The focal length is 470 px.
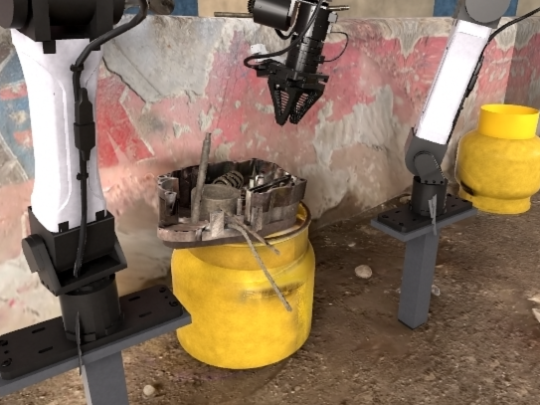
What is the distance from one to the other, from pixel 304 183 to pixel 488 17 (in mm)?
385

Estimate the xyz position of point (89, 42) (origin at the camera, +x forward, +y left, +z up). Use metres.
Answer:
(0.407, 0.156, 0.138)

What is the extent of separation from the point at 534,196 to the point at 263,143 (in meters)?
1.064

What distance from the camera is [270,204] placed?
76.6cm

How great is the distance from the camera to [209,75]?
3.217ft

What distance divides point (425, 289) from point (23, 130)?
781 millimetres

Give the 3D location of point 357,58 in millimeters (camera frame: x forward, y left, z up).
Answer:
(1241, -235, 388)

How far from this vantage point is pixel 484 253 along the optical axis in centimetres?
122.6

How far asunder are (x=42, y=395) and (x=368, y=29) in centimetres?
111.1

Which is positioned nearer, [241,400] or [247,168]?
[241,400]

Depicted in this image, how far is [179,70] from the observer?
941 mm

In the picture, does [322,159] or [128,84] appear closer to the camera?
[128,84]

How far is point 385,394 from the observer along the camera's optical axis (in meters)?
0.783

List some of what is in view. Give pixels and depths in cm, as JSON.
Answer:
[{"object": "open grey crankcase", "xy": [232, 222], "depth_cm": 73.7}, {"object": "yellow container", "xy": [502, 180], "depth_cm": 140.8}]

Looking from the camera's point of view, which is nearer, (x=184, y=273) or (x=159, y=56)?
(x=184, y=273)

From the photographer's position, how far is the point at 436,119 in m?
0.773

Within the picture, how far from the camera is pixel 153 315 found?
56.9 centimetres

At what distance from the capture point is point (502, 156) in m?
1.385
